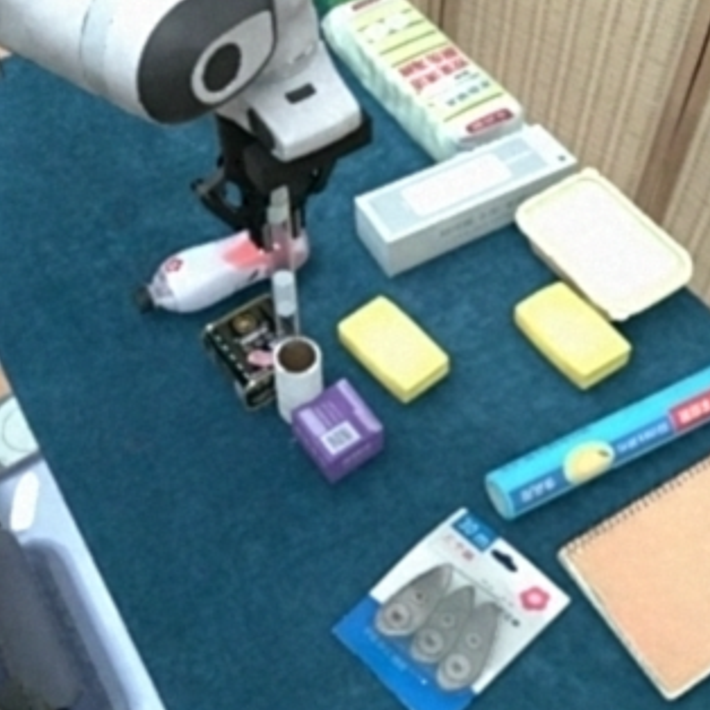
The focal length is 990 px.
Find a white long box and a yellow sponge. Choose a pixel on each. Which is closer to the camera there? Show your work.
White long box: at (512, 172), depth: about 117.7 cm
Yellow sponge: at (584, 340), depth: about 105.0 cm
Comparison: 105.0 < 117.7
Closer: yellow sponge
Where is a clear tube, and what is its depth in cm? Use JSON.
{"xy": [281, 261], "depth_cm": 85.4}
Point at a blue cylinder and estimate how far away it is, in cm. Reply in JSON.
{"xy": [672, 421], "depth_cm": 97.9}
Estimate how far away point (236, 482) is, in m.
1.004
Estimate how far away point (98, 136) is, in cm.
135.2
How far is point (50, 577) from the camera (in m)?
1.281
